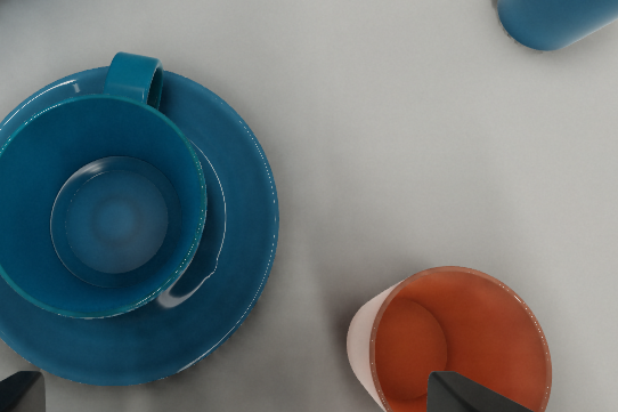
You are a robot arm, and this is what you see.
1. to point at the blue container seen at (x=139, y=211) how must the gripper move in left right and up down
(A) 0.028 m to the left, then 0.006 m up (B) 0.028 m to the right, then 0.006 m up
(A) 0.028 m to the left, then 0.006 m up
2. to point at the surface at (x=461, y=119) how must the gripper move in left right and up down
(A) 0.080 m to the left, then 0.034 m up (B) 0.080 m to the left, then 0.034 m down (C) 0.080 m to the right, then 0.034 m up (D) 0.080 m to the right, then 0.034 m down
(C) 0.080 m to the right, then 0.034 m up
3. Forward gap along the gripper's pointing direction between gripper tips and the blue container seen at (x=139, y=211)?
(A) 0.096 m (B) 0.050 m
(A) 0.096 m
